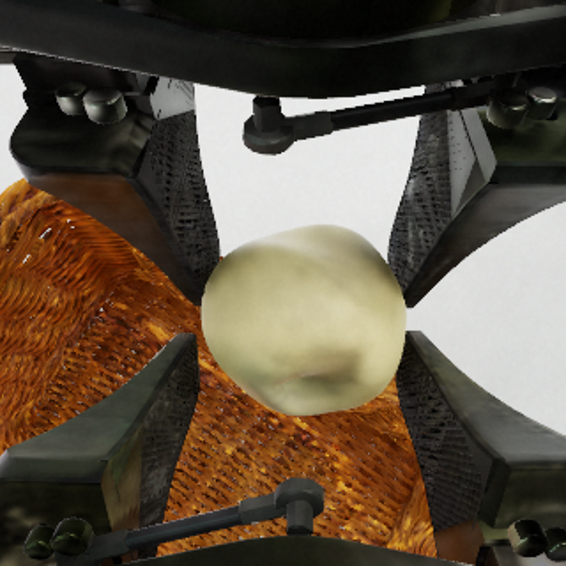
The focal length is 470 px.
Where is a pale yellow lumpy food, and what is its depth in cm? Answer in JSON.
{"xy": [331, 345], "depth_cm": 11.1}
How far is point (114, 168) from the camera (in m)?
0.078
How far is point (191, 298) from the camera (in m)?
0.135
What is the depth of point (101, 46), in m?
0.066
